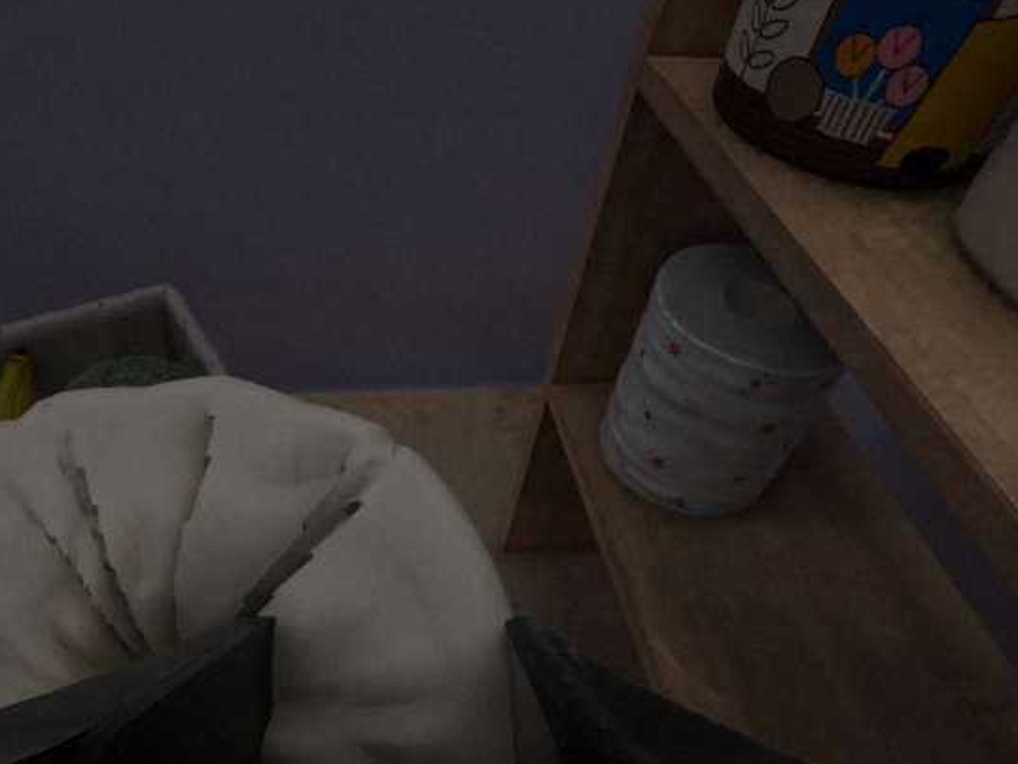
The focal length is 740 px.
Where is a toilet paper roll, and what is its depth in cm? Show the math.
Location: (718, 434)
Opposite edges: (635, 335), (803, 433)
Size in the image = sqrt((803 - 635)^2 + (433 - 335)^2) = 194 px
True size: about 10.2 cm
Depth = focal length * true size / size in the image = 740 * 10.2 / 194 = 38.9 cm
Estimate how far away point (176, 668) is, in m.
0.076
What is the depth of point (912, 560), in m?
0.436
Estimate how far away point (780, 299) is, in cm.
39.7
